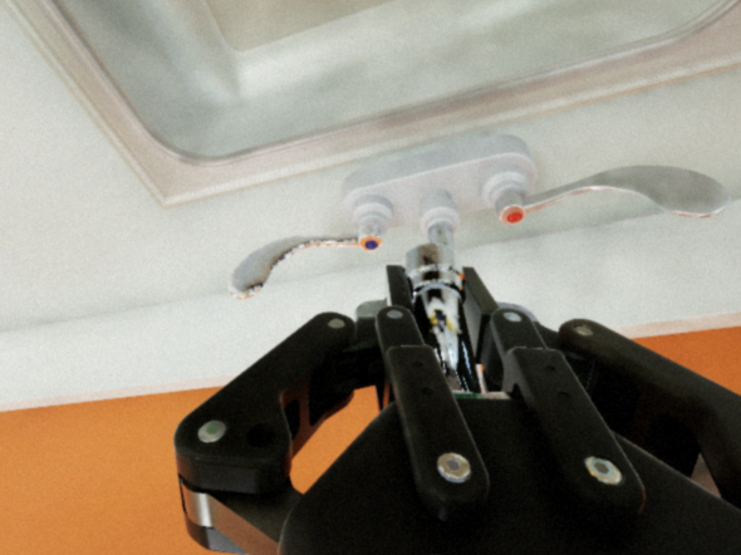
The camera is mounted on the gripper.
the faucet handle at (251, 278) side-to-side offset relative to the gripper - left by 105 mm
end effector to the faucet handle at (251, 278) axial - 105 mm
